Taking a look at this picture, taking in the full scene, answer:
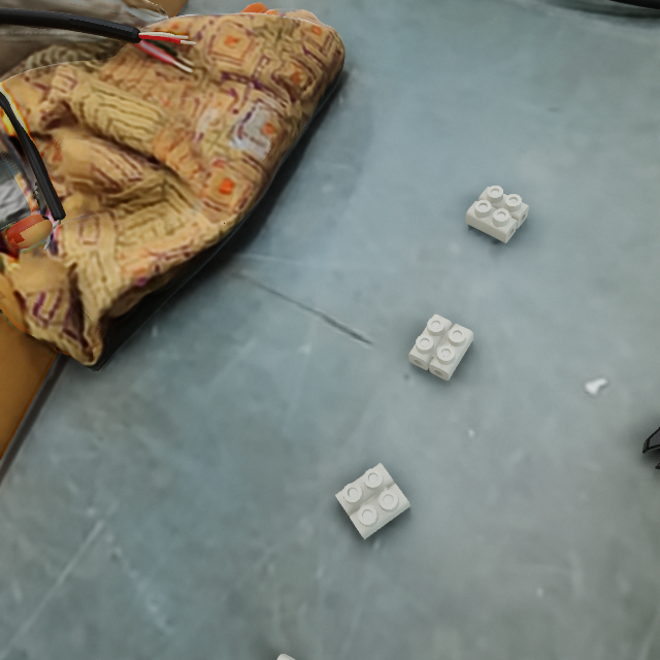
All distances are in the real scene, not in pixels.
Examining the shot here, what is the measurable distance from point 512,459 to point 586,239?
0.120 metres

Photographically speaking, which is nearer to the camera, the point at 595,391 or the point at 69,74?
the point at 595,391

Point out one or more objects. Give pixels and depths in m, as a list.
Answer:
- patterned cloth bag (163, 206): 0.334 m
- white connector (383, 495): 0.243 m

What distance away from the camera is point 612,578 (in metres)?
0.229

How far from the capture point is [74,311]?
0.296 m

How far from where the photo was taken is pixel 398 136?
350mm

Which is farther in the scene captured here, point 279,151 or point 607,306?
point 279,151

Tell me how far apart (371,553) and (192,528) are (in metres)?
0.081

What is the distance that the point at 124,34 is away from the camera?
0.320 meters

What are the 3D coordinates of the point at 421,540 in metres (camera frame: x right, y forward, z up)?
(0.038, 0.247, -0.087)

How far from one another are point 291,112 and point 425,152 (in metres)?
0.079

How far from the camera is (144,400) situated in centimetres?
30.0

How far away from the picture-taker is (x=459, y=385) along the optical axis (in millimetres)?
275

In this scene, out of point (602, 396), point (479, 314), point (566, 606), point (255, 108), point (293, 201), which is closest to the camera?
point (566, 606)

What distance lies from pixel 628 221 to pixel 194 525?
0.256m

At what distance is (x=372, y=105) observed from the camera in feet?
1.199

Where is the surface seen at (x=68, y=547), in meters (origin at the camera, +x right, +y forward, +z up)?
(-0.119, 0.272, -0.099)

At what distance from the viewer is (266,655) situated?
0.238 meters
